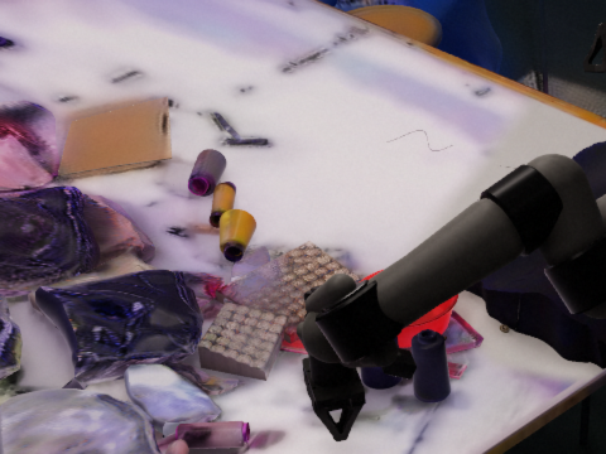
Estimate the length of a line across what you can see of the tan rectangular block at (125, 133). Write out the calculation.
Real size: about 17.9 cm
Opposite edges: (65, 143), (170, 127)
Size in the image = sqrt((170 - 65)^2 + (143 - 127)^2) = 106 px
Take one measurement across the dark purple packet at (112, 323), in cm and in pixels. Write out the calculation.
Real size: about 20.4 cm
Opposite edges: (63, 337), (196, 300)
Size in the image = sqrt((196 - 63)^2 + (337 - 300)^2) = 138 px
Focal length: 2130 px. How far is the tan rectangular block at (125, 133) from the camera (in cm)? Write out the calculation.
Depth = focal length * real size / size in the image = 2130 * 17.9 / 106 = 359.7 cm
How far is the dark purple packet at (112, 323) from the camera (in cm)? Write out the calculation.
Depth = focal length * real size / size in the image = 2130 * 20.4 / 138 = 314.9 cm
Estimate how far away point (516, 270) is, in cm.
306.9
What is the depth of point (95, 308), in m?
3.08
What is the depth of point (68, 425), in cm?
287.7
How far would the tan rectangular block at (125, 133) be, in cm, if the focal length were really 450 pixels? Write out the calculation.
Depth = focal length * real size / size in the image = 450 * 17.9 / 106 = 76.0 cm
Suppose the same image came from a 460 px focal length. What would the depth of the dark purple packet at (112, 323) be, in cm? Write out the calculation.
Depth = focal length * real size / size in the image = 460 * 20.4 / 138 = 68.0 cm
